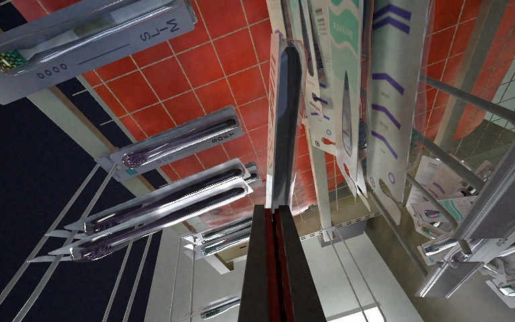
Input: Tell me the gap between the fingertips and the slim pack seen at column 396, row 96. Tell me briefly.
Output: approx 0.095 m
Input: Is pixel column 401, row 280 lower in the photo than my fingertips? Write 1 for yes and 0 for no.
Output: 1.
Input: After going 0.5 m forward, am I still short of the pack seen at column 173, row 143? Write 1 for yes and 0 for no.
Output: 0
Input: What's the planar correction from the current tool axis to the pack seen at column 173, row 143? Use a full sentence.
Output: Move the gripper 0.136 m to the left and 0.051 m down.
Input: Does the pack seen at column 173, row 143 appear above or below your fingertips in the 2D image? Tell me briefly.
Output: In the 2D image, the pack seen at column 173, row 143 is above the fingertips.
